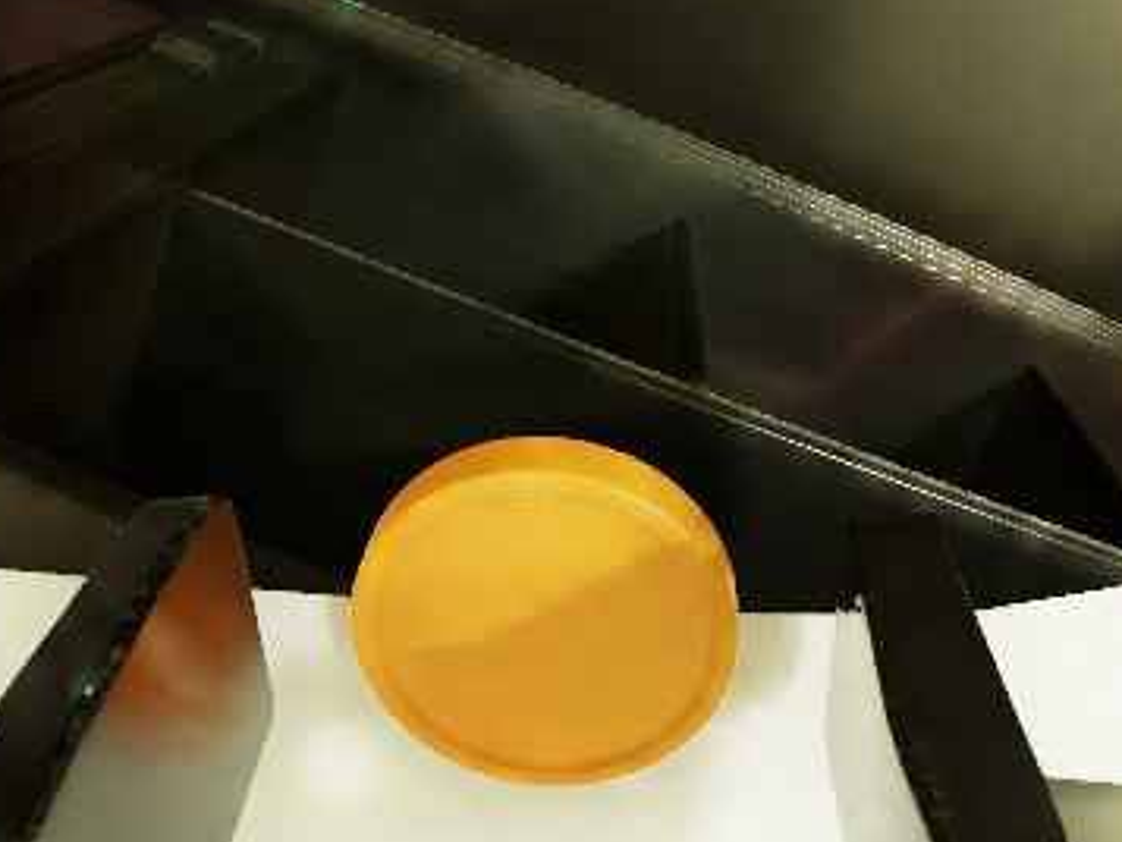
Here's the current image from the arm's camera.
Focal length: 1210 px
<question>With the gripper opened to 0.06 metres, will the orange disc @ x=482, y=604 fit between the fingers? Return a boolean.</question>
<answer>True</answer>
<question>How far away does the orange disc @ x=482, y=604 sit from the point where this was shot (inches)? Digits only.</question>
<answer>3.7</answer>
